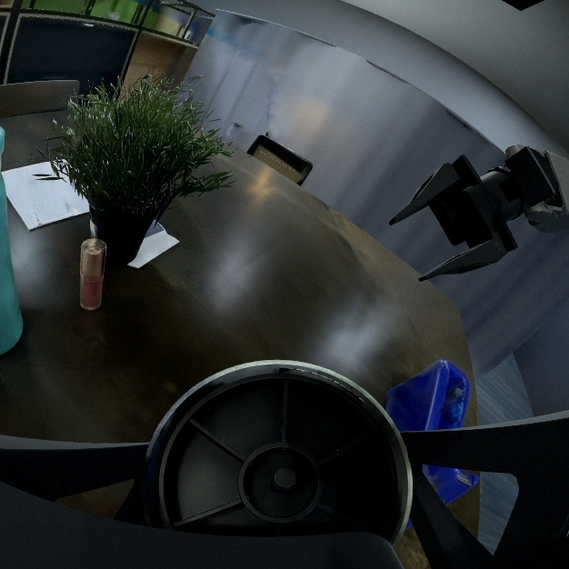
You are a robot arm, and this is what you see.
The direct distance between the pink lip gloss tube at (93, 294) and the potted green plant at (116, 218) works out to 8.6 cm.
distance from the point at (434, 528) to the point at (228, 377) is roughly 8.1 cm
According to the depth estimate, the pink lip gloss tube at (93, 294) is 26.8 cm from the camera.
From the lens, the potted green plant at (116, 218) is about 29.0 cm away.
